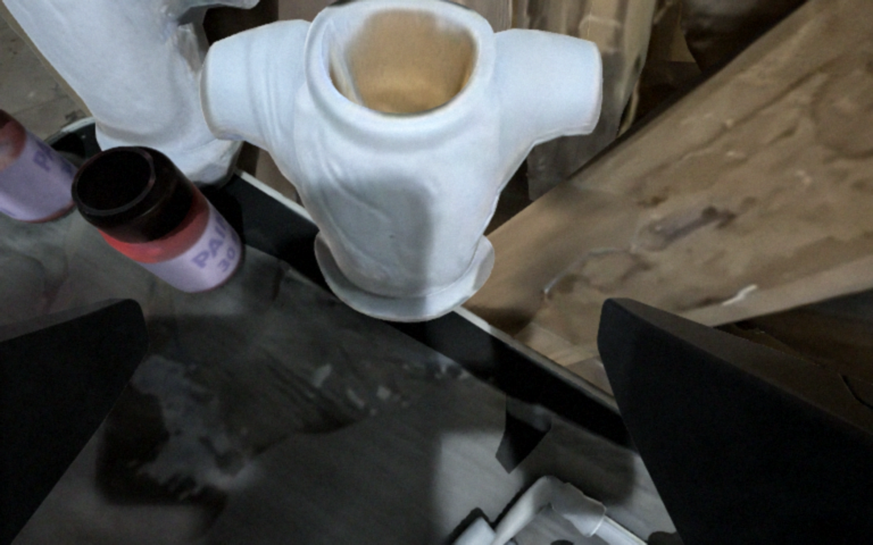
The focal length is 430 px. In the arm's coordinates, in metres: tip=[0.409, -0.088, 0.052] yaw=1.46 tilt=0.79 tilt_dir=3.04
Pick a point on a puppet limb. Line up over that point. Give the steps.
Puppet limb: at (570, 495)
Spot straight below the gripper: (407, 394)
Error right in the image ≈ 0.058 m
Error up in the image ≈ -0.036 m
Image right, in the arm's axes = (cos(yaw), sin(yaw)) = (cos(1.46), sin(1.46)) = (0.111, 0.994)
Image up, in the arm's axes = (-sin(yaw), cos(yaw)) = (-0.994, 0.111)
Move = error right × image right + error up × image up = 0.058 × (0.111, 0.994) + (-0.036) × (-0.994, 0.111) = (0.042, 0.054) m
New position = tip + move = (0.409, -0.088) + (0.042, 0.054) = (0.451, -0.034) m
Distance to move = √(0.042² + 0.054²) = 0.068 m
Lined up before moving (within 0.02 m)? 0.068 ≥ 0.02, so no
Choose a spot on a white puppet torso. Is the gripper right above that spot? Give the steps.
White puppet torso: at (434, 166)
Spot straight below the gripper: (407, 394)
Error right in the image ≈ 0.011 m
Error up in the image ≈ 0.042 m
Image right, in the arm's axes = (cos(yaw), sin(yaw)) = (cos(1.46), sin(1.46)) = (0.111, 0.994)
Image up, in the arm's axes = (-sin(yaw), cos(yaw)) = (-0.994, 0.111)
Move = error right × image right + error up × image up = 0.011 × (0.111, 0.994) + 0.042 × (-0.994, 0.111) = (-0.041, 0.016) m
New position = tip + move = (0.409, -0.088) + (-0.041, 0.016) = (0.368, -0.072) m
Distance to move = √((-0.041)² + 0.016²) = 0.044 m
Lined up (within 0.02 m)? 0.044 ≥ 0.02, so no
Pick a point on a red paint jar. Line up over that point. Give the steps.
Red paint jar: at (201, 257)
Spot straight below the gripper: (407, 394)
Error right in the image ≈ -0.080 m
Error up in the image ≈ 0.047 m
Image right, in the arm's axes = (cos(yaw), sin(yaw)) = (cos(1.46), sin(1.46)) = (0.111, 0.994)
Image up, in the arm's axes = (-sin(yaw), cos(yaw)) = (-0.994, 0.111)
Move = error right × image right + error up × image up = -0.080 × (0.111, 0.994) + 0.047 × (-0.994, 0.111) = (-0.056, -0.074) m
New position = tip + move = (0.409, -0.088) + (-0.056, -0.074) = (0.353, -0.162) m
Distance to move = √((-0.056)² + (-0.074)²) = 0.093 m
Lined up before moving (within 0.02 m)? 0.093 ≥ 0.02, so no
